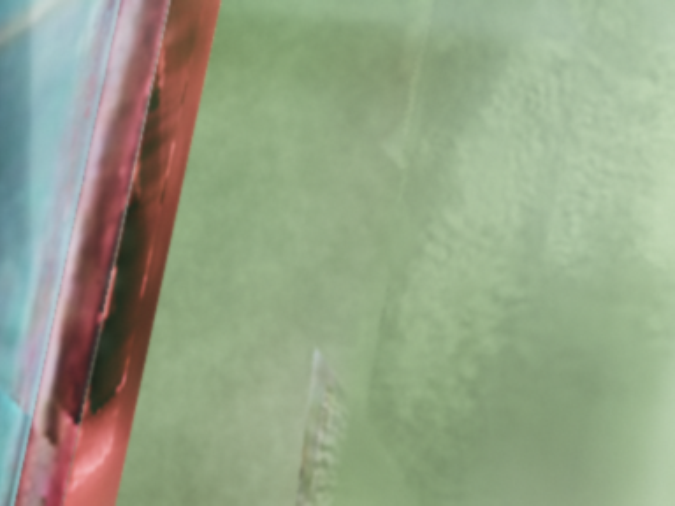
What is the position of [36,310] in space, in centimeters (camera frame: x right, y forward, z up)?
(-5.9, 18.4, -1.1)

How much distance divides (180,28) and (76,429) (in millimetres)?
81

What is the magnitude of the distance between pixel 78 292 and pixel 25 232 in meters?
0.017

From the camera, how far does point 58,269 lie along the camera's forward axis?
18.3 centimetres

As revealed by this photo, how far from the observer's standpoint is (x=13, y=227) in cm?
18.7

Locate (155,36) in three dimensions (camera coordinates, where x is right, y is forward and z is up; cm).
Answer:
(-3.5, 18.1, 4.2)

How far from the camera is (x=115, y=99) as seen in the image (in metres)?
0.182

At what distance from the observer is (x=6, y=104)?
0.190 meters

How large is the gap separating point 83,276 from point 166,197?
25 mm

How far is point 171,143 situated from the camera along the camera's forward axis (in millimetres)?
192

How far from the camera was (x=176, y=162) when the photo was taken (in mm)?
196

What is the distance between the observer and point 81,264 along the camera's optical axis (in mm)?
182

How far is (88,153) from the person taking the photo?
0.183m

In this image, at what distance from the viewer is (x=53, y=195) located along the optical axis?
0.185 meters

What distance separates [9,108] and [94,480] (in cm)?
7.7

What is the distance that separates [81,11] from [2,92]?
0.92 inches

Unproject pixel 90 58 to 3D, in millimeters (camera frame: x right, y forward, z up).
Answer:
(-49, 185, 38)

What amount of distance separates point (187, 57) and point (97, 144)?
2.6cm
